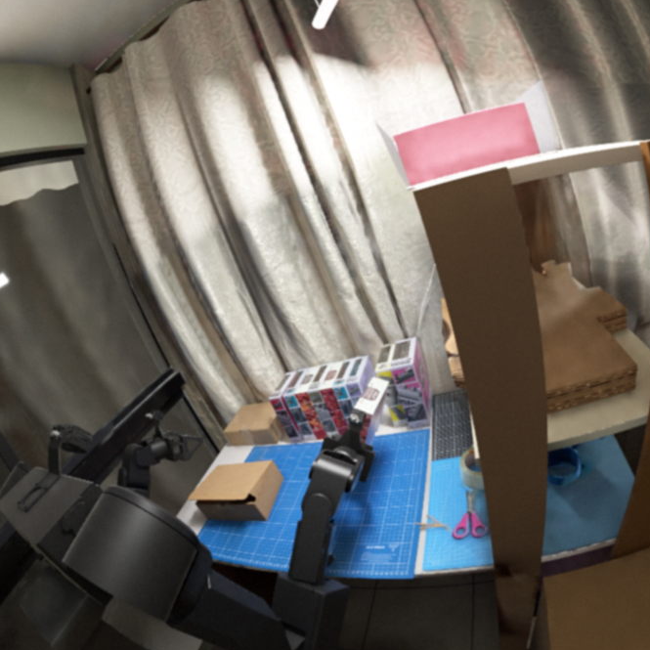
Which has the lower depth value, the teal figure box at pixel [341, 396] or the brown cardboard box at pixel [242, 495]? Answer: The brown cardboard box
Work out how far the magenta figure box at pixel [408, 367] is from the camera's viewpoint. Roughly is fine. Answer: 86 centimetres
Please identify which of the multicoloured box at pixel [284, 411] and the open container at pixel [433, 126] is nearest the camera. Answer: The open container
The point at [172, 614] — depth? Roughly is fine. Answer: 26 centimetres
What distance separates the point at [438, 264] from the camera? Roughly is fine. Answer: 29 centimetres
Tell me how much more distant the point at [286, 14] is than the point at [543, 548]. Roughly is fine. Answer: 29 centimetres
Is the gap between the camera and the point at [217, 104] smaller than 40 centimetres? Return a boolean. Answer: False
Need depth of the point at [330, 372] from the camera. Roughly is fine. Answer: 105 centimetres
